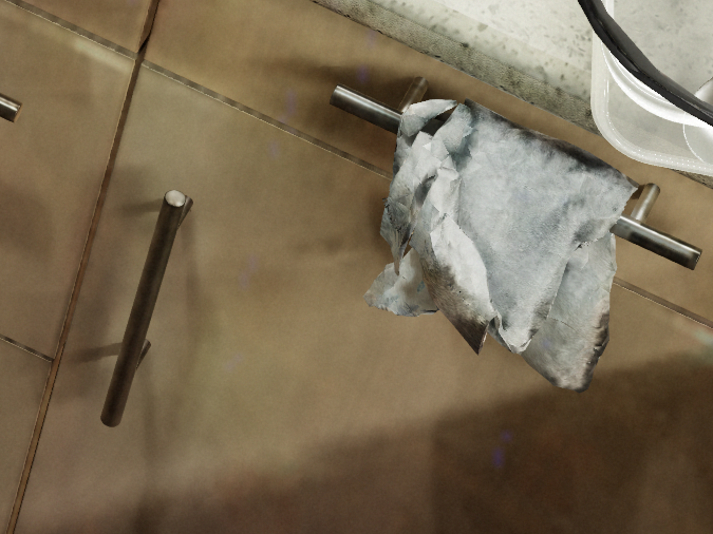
depth of pixel (207,157)
[feet] Roughly is fine. Return JSON. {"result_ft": 8}
What's the z-distance of the grey cloth at (531,221) from the camera? [feet] Roughly is fine. Return JSON. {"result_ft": 7}
What's the spatial distance between pixel (615,507) and the grey cloth at (531,221)? [feet] Roughly is fine. Return JSON. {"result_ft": 1}
Please tell me the depth of pixel (358,90) as seen from the camera. [feet] Roughly is fine. Return JSON. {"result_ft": 7}
Say the depth of pixel (38,19). [feet] Roughly is fine. Return JSON. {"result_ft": 8}
